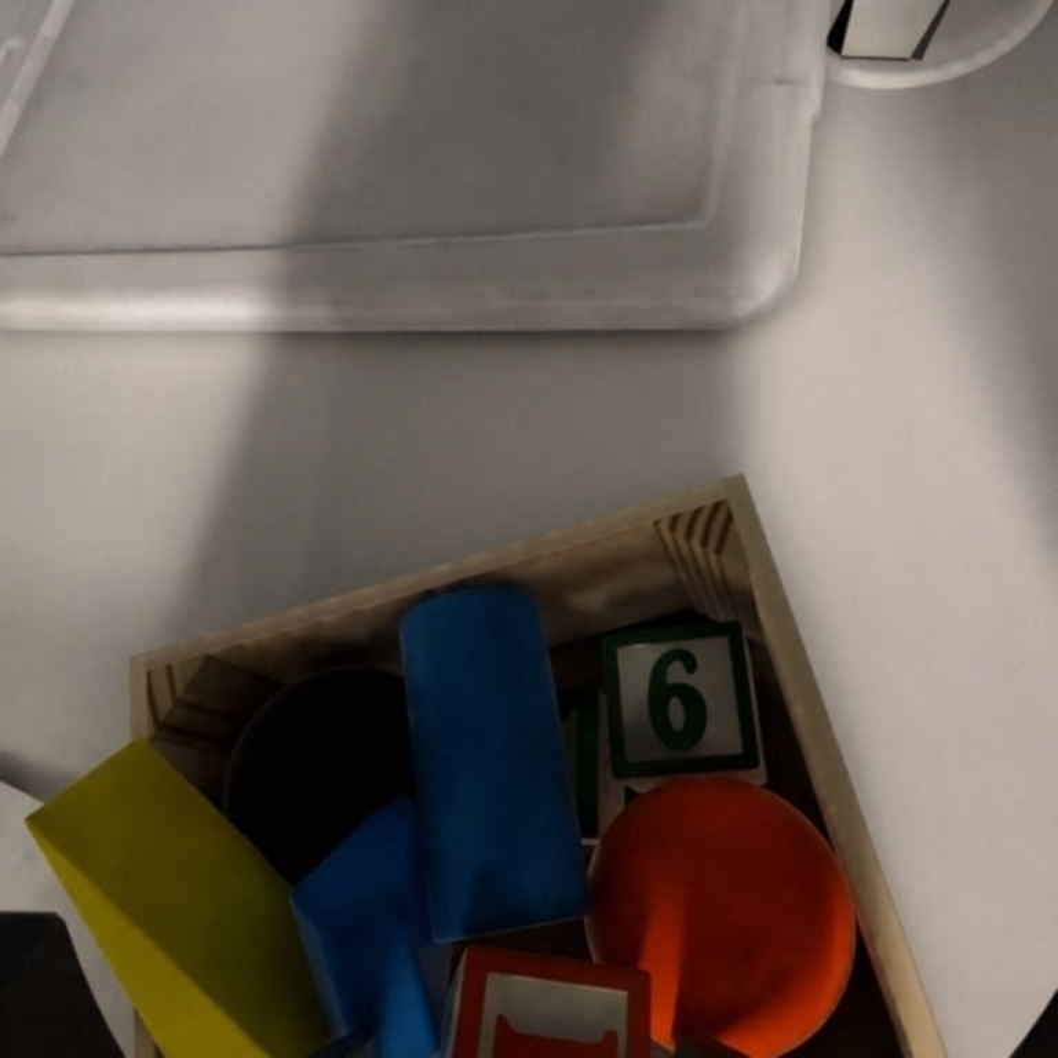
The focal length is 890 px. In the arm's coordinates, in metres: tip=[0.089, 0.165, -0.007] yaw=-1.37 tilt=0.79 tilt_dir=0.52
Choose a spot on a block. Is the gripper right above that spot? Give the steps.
Block: at (679, 728)
Going straight down, the gripper lands at: (553, 1035)
Offset right in the picture ≈ 0.025 m
Offset up in the picture ≈ 0.055 m
Picture right, in the arm's axes = (cos(yaw), sin(yaw)) = (cos(-1.37), sin(-1.37)) = (0.199, -0.980)
Picture up, in the arm's axes = (-sin(yaw), cos(yaw)) = (0.980, 0.199)
Move = offset right × picture right + offset up × picture up = 0.025 × (0.199, -0.980) + 0.055 × (0.980, 0.199) = (0.059, -0.014) m
New position = tip + move = (0.089, 0.165) + (0.059, -0.014) = (0.148, 0.151) m
Length of the move = √(0.059² + (-0.014)²) = 0.061 m
Lined up (within 0.02 m)? 0.061 ≥ 0.02, so no
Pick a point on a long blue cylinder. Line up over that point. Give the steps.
Long blue cylinder: at (503, 752)
Going straight down, the gripper lands at: (553, 1035)
Offset right in the picture ≈ -0.004 m
Offset up in the picture ≈ 0.047 m
Picture right, in the arm's axes = (cos(yaw), sin(yaw)) = (cos(-1.37), sin(-1.37)) = (0.199, -0.980)
Picture up, in the arm's axes = (-sin(yaw), cos(yaw)) = (0.980, 0.199)
Move = offset right × picture right + offset up × picture up = -0.004 × (0.199, -0.980) + 0.047 × (0.980, 0.199) = (0.045, 0.013) m
New position = tip + move = (0.089, 0.165) + (0.045, 0.013) = (0.134, 0.178) m
Length of the move = √(0.045² + 0.013²) = 0.047 m
Already lined up (within 0.02 m)? 0.047 ≥ 0.02, so no
